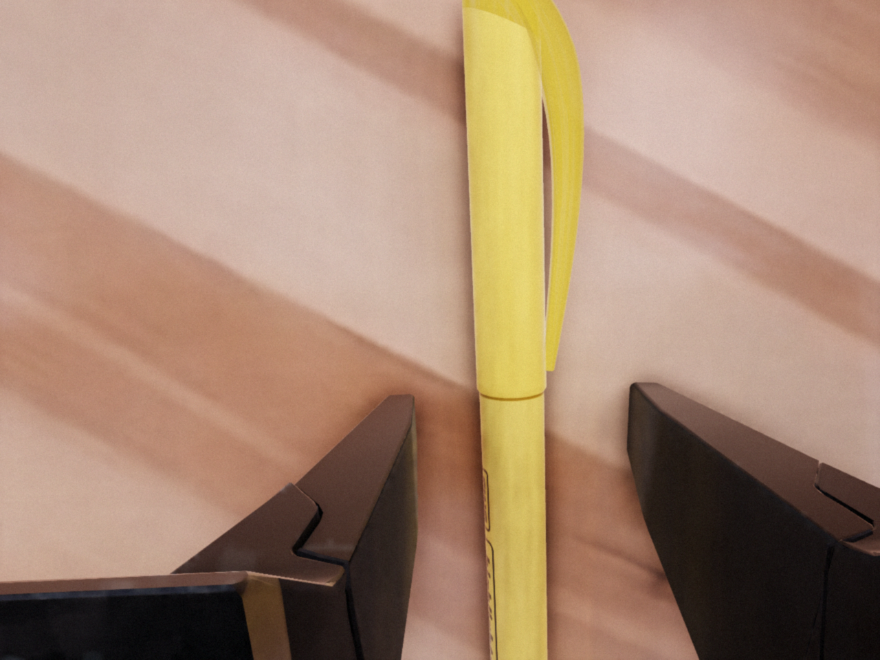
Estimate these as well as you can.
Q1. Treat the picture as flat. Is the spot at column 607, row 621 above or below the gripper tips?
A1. Below.

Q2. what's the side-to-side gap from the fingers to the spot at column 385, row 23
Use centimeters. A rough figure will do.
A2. 2 cm to the left.

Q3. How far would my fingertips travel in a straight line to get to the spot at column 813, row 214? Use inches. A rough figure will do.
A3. Roughly 2 in.

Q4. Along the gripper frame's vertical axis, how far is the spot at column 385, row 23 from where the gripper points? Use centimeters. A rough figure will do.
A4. 6 cm up.

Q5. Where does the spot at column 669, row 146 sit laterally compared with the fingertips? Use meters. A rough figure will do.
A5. 0.02 m to the right.

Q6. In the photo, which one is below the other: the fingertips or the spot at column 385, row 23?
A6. The fingertips.

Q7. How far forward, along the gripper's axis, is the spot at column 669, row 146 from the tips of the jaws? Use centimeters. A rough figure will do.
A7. Roughly 1 cm.

